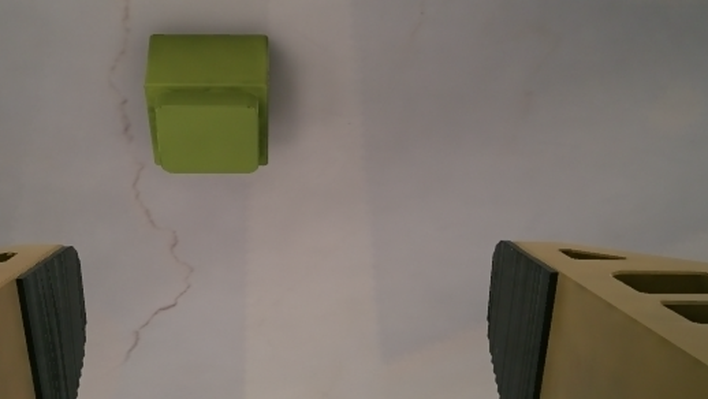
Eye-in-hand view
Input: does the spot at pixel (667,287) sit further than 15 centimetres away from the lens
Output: No.
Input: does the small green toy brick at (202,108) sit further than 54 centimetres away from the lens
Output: No.
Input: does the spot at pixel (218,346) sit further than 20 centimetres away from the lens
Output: Yes.
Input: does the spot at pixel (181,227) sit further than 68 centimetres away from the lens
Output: No.
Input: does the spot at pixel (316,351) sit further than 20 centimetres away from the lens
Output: Yes.
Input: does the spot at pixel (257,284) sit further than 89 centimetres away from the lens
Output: No.
